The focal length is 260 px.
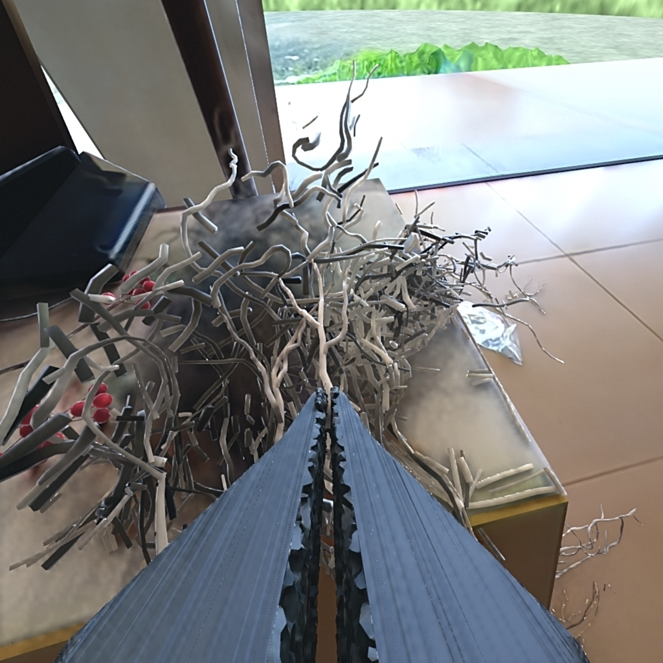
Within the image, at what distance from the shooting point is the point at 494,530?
146mm

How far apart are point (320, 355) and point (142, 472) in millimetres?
95

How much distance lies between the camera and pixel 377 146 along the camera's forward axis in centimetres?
21.2

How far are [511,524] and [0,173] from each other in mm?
592

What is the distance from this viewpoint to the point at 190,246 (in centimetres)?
28.0

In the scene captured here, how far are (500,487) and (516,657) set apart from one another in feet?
0.557

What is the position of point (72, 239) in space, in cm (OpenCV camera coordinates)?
(-25.8, -9.2, 25.5)

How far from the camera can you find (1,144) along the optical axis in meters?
0.292

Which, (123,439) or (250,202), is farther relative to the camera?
(250,202)

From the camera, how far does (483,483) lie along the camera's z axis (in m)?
0.154

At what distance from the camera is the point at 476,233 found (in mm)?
215

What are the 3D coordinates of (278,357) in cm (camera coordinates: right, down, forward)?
(-2.9, 1.4, 13.8)

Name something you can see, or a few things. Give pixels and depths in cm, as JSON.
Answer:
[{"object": "long beige twig", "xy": [322, 364], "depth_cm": 11.2}]

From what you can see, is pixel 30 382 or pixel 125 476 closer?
pixel 125 476

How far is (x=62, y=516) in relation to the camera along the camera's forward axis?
0.149 metres

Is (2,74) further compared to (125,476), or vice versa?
(2,74)

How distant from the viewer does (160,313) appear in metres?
0.119

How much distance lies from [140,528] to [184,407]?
9.4 centimetres
